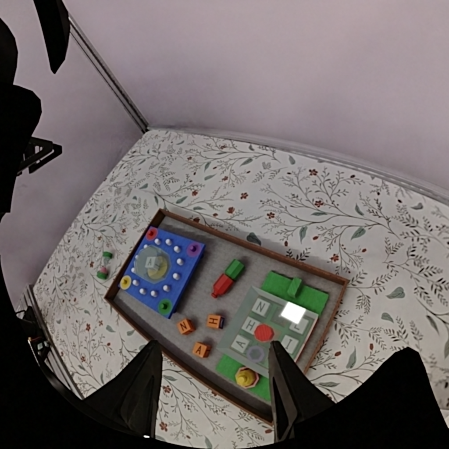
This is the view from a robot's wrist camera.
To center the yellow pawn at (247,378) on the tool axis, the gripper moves 0.034 metres right and 0.190 metres down.
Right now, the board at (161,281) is 0.307 metres from the gripper tips.
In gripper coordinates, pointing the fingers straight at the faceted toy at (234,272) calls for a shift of 0.021 metres right and 0.117 metres down.
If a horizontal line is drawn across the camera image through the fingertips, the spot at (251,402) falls below it.
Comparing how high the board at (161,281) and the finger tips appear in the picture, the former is higher.
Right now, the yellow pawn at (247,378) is 0.211 metres from the gripper tips.
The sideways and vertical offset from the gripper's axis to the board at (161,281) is 0.104 metres left and 0.149 metres down.
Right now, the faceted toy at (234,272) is 0.261 metres from the gripper tips.
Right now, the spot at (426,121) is 0.421 metres from the gripper tips.
